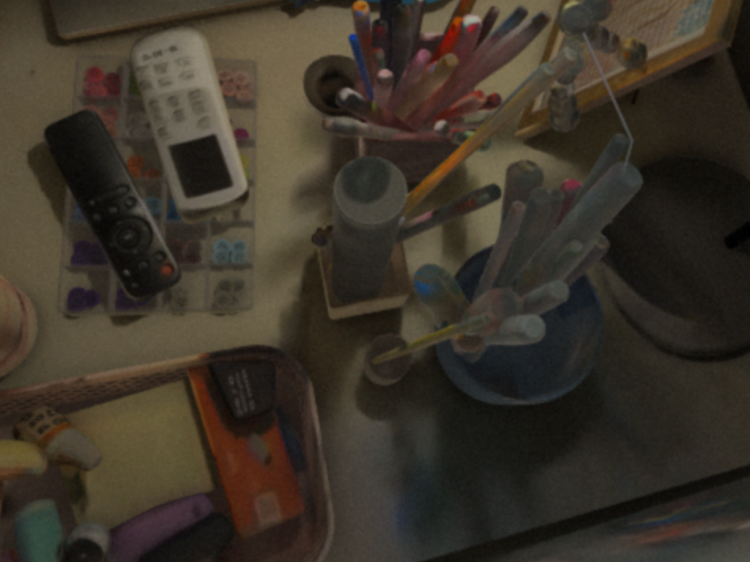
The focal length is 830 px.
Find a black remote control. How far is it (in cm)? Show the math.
Position in the image: (137, 235)
Endpoints: (66, 117), (159, 293)
Size in the image = √((159 - 66)² + (293 - 117)²) = 199 px
Actual size ≈ 14.1 cm
Distance = focal length · actual size / size in the image = 830 · 14.1 / 199 = 58.8 cm
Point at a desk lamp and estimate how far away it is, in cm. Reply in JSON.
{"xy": [686, 252], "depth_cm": 65.0}
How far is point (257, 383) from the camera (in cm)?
54.9
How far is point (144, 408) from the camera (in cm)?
54.9
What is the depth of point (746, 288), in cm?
65.4
